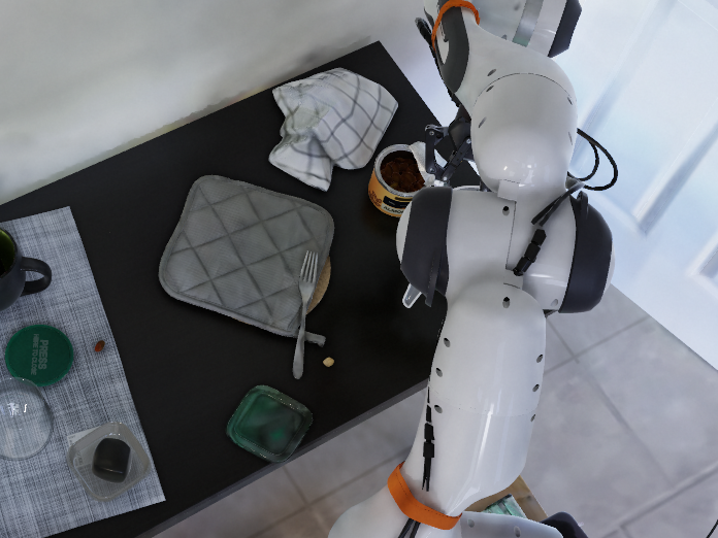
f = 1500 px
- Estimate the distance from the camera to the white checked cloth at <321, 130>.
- Somewhere near 2.13 metres.
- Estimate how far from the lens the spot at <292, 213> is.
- Depth: 2.10 metres.
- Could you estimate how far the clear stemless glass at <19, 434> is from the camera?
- Roughly 1.80 metres from the viewpoint.
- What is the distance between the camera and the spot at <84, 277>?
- Roughly 2.02 metres from the viewpoint.
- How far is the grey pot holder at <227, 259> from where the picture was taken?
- Close to 2.05 metres.
